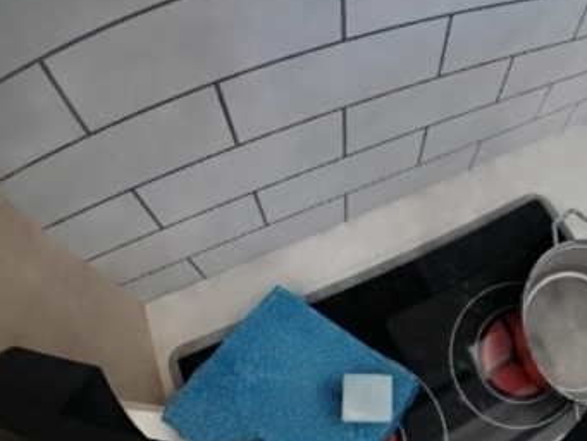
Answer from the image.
### Does the point at column 259, row 274 lie farther from the camera than the point at column 444, row 350? Reply YES or NO.
YES

### I'd like to know the distance between the white cube at pixel column 360, row 398 and the point at column 234, row 419. A rough figure will do. Don't use digits.
Seven centimetres

### Need depth of the white cube at pixel column 360, row 398 from the camera. A rough figure will do. Don't use digits.
Nineteen centimetres

### Along the viewing direction, how far away is the point at column 474, row 378? A rough figure will do. Don't use digits.
Twenty-one centimetres

### Could you estimate how far the point at column 537, row 424 is from the camera? A rough figure will do. Don't use digits.
Nineteen centimetres

### Could you estimate how far the point at column 234, row 419 is from the camera? A rough figure will do. Don't use digits.
Twenty-one centimetres

### Less than 46 centimetres between the lens and the point at column 506, row 312? Reply YES or NO.
YES

### If you stretched a string from the point at column 444, row 350 straight to the point at column 259, row 274, how long would it be? A rough figure will do. Don't use digits.
Twelve centimetres

